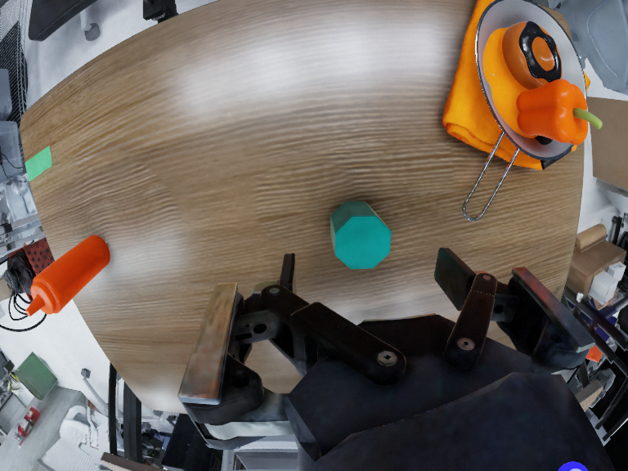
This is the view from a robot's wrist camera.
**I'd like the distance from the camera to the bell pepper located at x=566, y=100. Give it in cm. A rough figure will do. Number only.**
11

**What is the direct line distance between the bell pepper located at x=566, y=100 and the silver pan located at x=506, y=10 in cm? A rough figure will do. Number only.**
9

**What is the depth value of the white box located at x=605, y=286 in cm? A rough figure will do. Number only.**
73

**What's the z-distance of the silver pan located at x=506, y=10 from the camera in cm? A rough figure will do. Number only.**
12

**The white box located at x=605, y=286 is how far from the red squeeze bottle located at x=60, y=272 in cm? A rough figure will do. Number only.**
167

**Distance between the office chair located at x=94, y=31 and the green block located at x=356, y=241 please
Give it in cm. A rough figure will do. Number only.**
126

